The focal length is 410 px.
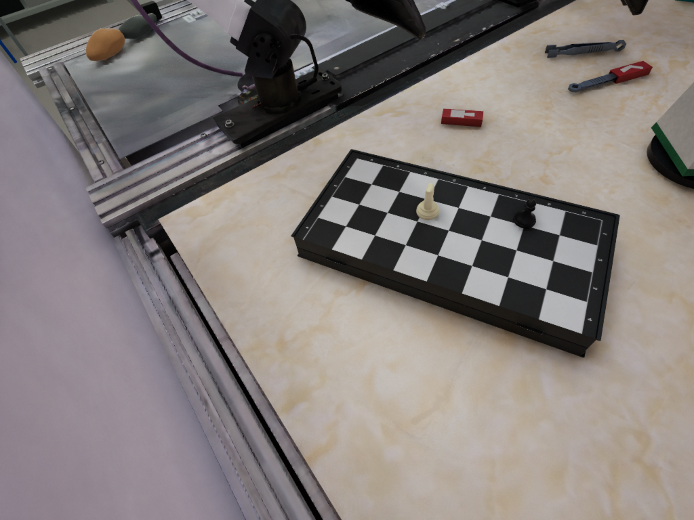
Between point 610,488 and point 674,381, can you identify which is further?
point 674,381

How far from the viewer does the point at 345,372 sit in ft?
1.321

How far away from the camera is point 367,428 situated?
370 mm

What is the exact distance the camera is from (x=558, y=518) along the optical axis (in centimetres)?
31.9

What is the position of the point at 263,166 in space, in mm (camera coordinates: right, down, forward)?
(-121, -135, 592)

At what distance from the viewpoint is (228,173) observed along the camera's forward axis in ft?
1.943

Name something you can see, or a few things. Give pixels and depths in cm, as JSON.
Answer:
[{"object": "red rectangular holder", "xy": [459, 114], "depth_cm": 60.0}, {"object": "black chess pawn", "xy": [526, 223], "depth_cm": 43.2}]

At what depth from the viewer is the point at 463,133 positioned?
0.595m

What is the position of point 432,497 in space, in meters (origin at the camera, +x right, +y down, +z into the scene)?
(0.070, 0.195, 0.335)

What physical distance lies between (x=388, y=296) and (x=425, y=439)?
149mm

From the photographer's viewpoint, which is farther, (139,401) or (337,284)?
(337,284)

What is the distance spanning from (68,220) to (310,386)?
28.3 cm

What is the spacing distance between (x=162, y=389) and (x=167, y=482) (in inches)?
4.80

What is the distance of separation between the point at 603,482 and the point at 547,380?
87mm

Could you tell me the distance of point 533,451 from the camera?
0.348 meters

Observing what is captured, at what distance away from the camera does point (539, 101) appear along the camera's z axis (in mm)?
622

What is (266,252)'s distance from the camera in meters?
0.500

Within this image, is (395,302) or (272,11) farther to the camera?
(272,11)
